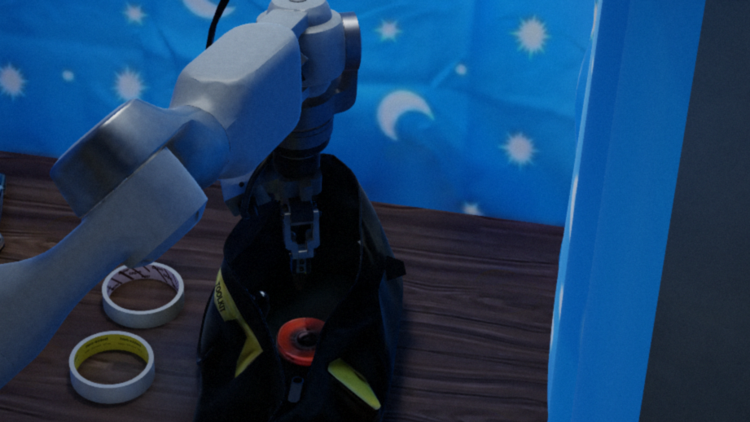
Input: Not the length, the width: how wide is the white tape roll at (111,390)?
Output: 0.09 m
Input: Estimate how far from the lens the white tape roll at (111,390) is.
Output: 1.91 m
